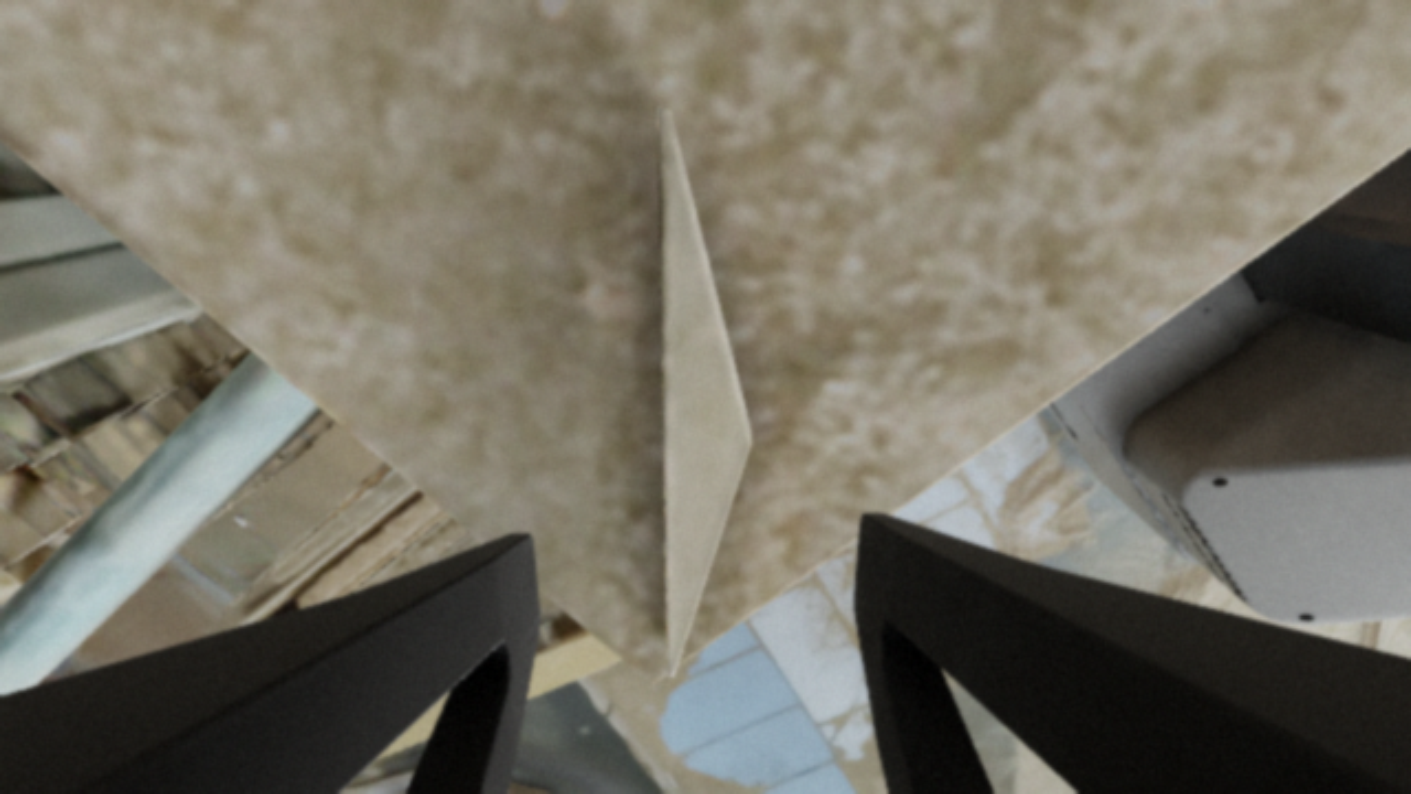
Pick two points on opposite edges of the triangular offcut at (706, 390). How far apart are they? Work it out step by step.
Physical size: about 1.2 cm
Edges: (661, 391), (740, 390)
Size in the image = sqrt((740 - 661)^2 + (391 - 390)^2) = 79 px
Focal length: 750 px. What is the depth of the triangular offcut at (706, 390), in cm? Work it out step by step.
Distance from the camera = focal length * physical size / size in the image = 750 * 1.2 / 79 = 11.4 cm
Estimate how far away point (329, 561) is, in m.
0.392
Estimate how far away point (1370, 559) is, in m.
0.637
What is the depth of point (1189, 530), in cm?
72.6
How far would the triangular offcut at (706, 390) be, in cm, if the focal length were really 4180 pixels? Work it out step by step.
Distance from the camera = focal length * physical size / size in the image = 4180 * 1.2 / 79 = 63.5 cm
